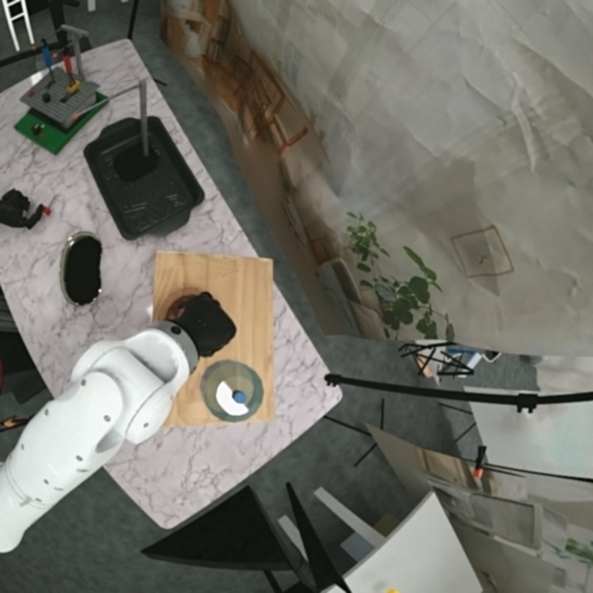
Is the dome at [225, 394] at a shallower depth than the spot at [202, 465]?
Yes.

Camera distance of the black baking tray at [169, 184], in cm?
75.2 cm.

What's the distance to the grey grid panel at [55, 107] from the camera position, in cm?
52.5 cm.

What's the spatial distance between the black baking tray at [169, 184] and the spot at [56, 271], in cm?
40.2 cm.

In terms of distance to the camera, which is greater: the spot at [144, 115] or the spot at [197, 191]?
The spot at [197, 191].

